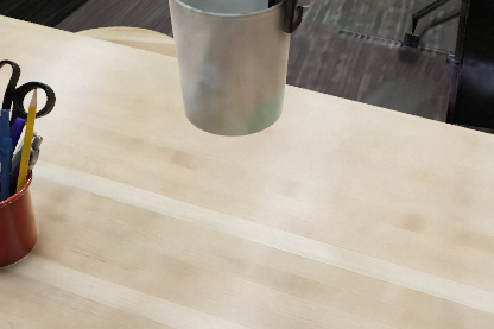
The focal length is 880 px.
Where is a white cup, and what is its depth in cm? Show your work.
Pixel: (204, 7)
Edges: (175, 54), (289, 38)
Size in pixels = sqrt((289 - 175)^2 + (54 - 38)^2) = 115 px
True size: about 9.0 cm
Distance from the camera = focal length * true size / size in pixels = 880 * 9.0 / 115 = 68.9 cm
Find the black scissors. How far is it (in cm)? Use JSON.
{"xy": [11, 90], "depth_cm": 86.4}
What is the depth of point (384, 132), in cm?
106.0
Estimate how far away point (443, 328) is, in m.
0.810
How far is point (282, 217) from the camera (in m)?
0.928
